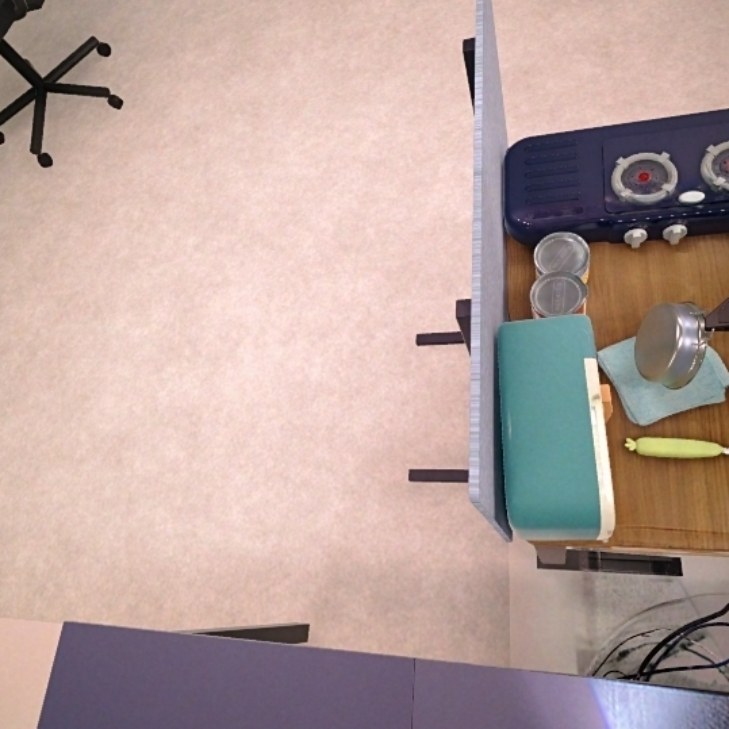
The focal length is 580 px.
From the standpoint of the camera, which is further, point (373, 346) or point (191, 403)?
point (191, 403)

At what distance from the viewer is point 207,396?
172.5 centimetres

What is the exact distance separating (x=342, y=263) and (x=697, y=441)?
4.135 ft

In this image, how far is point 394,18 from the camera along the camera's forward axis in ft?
6.879

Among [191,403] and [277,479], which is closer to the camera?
[277,479]

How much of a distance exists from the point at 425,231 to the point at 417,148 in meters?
0.325

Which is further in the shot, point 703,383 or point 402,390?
point 402,390

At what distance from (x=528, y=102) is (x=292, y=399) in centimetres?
116.5

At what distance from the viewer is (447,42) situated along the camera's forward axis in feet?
6.468

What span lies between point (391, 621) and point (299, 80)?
6.036 feet

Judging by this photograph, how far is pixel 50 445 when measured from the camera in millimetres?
1836

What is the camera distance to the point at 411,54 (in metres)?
2.000

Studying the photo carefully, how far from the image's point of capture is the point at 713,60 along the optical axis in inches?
64.01

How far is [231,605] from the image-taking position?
1467 millimetres

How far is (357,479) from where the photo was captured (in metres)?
1.488

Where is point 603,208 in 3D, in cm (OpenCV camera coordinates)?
(32.0, -20.8, 75.8)

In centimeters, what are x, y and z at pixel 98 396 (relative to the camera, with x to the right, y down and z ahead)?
(-83.6, 10.2, 185.2)

